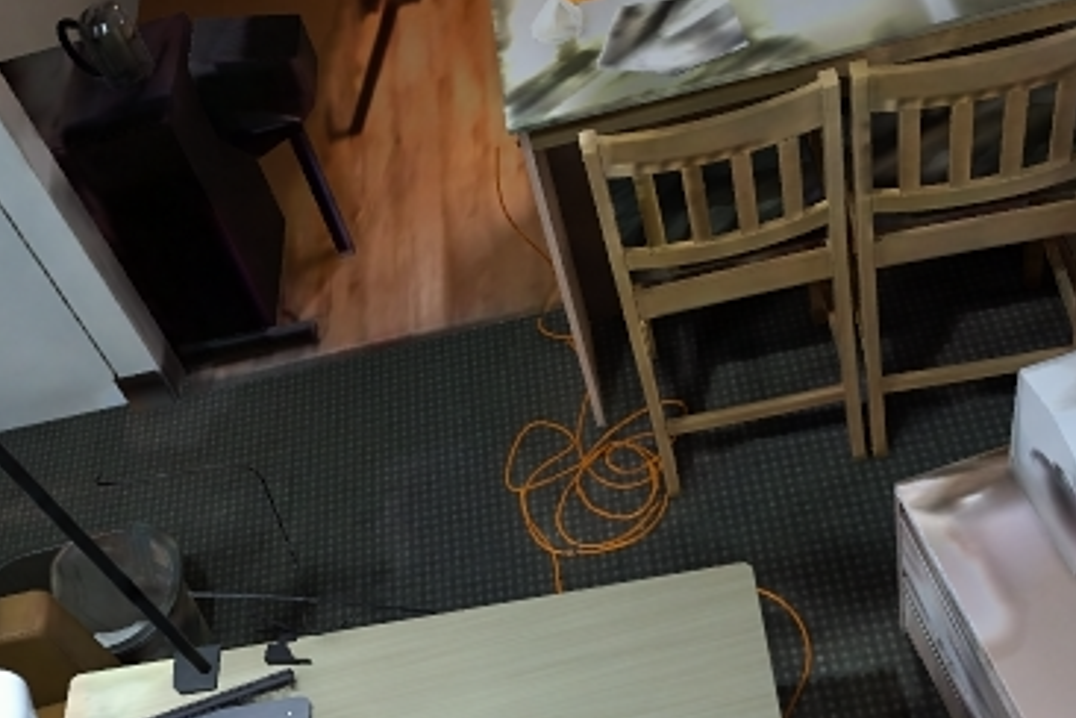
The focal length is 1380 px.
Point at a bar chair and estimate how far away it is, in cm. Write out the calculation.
Position in the image: (636, 257)
Endpoints: (626, 319), (849, 263)
Size in pixels = √((849 − 626)² + (319 − 263)²) = 230 px
Real size ≈ 46.0 cm
Distance = focal length × real size ÷ size in pixels = 1380 × 46.0 ÷ 230 = 276.0 cm
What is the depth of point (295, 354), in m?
3.973
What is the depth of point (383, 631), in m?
2.356
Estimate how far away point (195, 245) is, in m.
3.789
